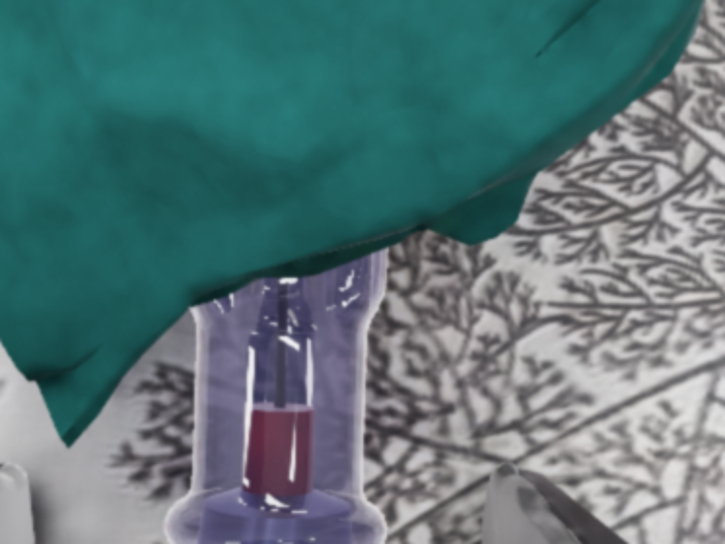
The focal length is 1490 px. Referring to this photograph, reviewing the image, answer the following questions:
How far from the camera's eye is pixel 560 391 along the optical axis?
0.509 feet

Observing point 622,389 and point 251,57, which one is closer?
point 251,57

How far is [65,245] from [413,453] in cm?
5.4

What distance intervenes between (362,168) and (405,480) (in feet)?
0.201

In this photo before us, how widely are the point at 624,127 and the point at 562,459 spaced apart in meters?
0.035

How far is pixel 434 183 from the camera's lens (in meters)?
0.099

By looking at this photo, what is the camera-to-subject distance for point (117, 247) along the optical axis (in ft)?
0.371

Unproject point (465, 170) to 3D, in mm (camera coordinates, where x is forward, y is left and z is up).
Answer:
(97, -7, 7)

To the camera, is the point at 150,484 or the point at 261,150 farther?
the point at 150,484

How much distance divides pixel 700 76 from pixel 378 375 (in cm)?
4.5

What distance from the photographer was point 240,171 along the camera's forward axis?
0.104 meters

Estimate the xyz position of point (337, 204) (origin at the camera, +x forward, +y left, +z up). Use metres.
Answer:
(0.103, 0.002, 0.005)

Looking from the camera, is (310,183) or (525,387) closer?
(310,183)

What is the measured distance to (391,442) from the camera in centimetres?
15.4

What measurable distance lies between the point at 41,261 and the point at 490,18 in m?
0.041

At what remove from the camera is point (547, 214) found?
0.506 feet

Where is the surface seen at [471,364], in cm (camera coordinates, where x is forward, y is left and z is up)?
(15.4, -1.1, -1.0)

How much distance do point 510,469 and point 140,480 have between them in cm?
3.8

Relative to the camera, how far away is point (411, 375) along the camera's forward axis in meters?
0.154

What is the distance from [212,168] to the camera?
0.106 metres

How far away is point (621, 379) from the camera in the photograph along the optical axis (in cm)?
15.5
